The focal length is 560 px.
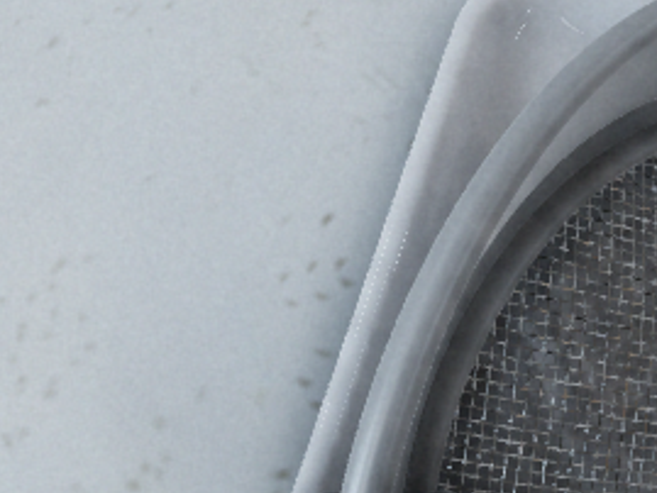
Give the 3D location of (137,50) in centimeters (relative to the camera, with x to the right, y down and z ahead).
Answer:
(-5.1, -5.0, 13.3)

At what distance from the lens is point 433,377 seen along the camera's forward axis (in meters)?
0.097

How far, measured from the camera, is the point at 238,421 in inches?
4.31

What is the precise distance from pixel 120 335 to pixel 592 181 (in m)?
0.105

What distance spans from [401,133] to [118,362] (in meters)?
0.081

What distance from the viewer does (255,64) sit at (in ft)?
0.424

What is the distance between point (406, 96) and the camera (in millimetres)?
125

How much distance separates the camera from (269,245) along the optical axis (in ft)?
0.387

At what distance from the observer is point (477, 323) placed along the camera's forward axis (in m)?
0.099

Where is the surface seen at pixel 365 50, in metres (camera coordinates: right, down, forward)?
(0.008, -0.047, 0.128)

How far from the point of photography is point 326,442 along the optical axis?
0.312 ft

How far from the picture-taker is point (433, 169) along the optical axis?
0.107 m

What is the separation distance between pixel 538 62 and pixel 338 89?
49 millimetres

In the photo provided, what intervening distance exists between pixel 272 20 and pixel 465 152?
6.0 centimetres

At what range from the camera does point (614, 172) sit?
10.4cm

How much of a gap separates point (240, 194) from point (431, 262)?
0.226 feet

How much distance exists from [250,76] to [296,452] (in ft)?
0.280

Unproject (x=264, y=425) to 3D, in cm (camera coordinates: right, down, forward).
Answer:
(-1.3, 3.6, 10.9)
